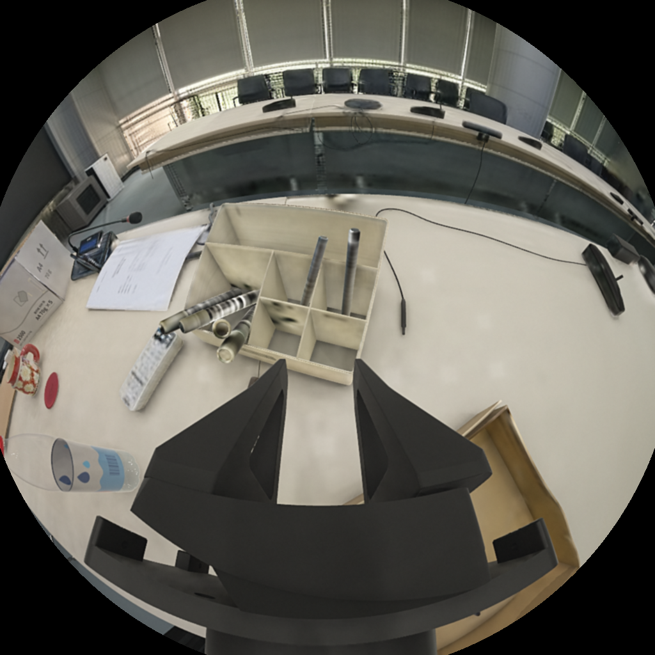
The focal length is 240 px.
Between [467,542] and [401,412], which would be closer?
[467,542]

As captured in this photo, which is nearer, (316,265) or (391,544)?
(391,544)

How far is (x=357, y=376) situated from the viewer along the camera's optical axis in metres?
0.101

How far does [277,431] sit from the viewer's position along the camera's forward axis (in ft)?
0.305

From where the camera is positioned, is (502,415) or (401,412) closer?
(401,412)

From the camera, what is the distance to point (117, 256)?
41.5cm

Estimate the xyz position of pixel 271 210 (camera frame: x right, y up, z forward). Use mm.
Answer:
(-70, 147, 272)

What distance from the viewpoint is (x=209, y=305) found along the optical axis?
0.285 metres

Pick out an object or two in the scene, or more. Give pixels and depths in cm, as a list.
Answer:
- grey pen (351, 244): 21.3 cm
- long white block (159, 362): 27.7 cm
- white paper sheet (133, 270): 38.9 cm
- clear water bottle (96, 463): 15.3 cm

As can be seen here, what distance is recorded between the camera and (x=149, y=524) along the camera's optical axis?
26mm

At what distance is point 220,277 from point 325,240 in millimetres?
184

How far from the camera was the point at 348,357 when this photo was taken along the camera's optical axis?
11.68 inches

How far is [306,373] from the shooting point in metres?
0.289

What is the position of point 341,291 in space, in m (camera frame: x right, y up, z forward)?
(0.017, 0.043, 0.291)

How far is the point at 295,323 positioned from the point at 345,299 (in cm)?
6.6

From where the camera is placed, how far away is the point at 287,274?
0.951 ft

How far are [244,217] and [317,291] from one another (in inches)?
6.22

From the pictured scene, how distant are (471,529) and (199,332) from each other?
30.4 cm
